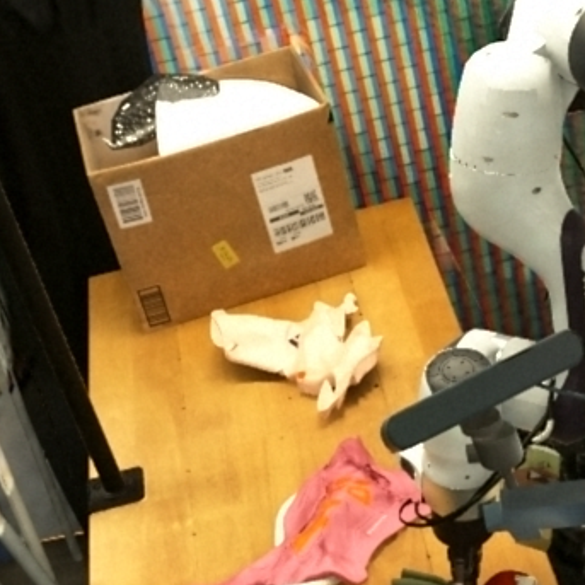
the camera and the open cardboard box @ (188, 268) more than 1.2 meters apart?
Answer:
yes
Which is further off, the spot at (517, 420) or the spot at (208, 374)? Reply in plain English.
Answer:
Comparing the spot at (208, 374) and the spot at (517, 420), the more distant object is the spot at (208, 374).
Could you tell me how far apart the spot at (531, 147) and the open cardboard box @ (188, 268) really are? Reply in plain English.
Answer:
The spot at (531, 147) and the open cardboard box @ (188, 268) are 1.0 meters apart.
The spot at (365, 287) is how far from the camera? Reply in plain English.
Answer:
The distance between the lens and the spot at (365, 287) is 2.3 meters.
Out of the spot at (145, 256) and the spot at (531, 147), which is closer in? Reply in plain English.
Answer:
Comparing how far the spot at (145, 256) and the spot at (531, 147) are from the camera, the nearer is the spot at (531, 147).
From the camera, how far is the spot at (272, 333)? Reply in plain English.
Answer:
Relative to the camera, the spot at (272, 333) sits at a depth of 2.2 meters.
does the spot at (149, 215) sit further than 1 meter away from the lens
Answer:
yes
